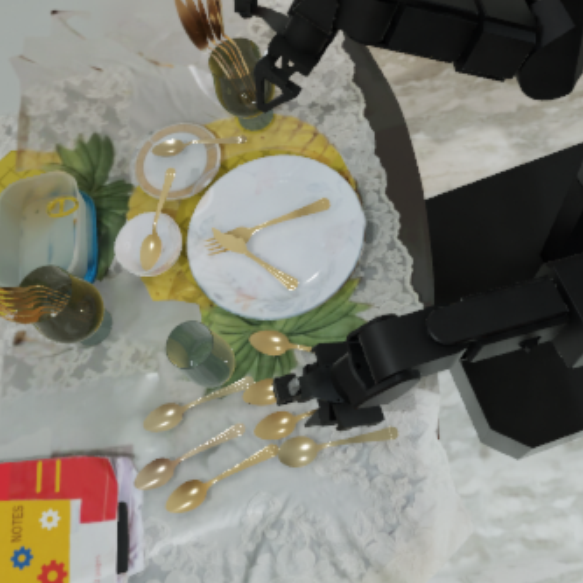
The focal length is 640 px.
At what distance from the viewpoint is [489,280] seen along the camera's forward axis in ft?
4.707

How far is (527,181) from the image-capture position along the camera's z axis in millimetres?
1502

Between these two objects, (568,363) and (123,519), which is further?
(123,519)

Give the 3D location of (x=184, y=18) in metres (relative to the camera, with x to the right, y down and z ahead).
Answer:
(-0.145, -0.374, 0.849)

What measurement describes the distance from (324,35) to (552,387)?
2.936 feet

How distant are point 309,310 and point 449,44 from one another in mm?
395

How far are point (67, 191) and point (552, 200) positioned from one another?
1.072 m

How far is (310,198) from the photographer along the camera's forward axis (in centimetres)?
95.5

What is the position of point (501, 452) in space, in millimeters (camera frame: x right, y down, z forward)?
(487, 367, 1504)

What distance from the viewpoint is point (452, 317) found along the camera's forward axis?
669mm

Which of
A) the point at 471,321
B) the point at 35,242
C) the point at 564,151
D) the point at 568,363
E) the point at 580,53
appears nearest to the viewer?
the point at 471,321

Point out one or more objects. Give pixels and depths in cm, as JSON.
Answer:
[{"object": "white dinner plate", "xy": [272, 193], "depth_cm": 97.0}]

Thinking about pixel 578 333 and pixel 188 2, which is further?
pixel 188 2

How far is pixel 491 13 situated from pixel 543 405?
84.4cm

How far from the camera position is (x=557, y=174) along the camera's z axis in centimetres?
149.5

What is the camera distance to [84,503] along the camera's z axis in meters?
0.829

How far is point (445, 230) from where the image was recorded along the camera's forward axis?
1.495 m

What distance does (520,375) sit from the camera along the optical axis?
1.353 m
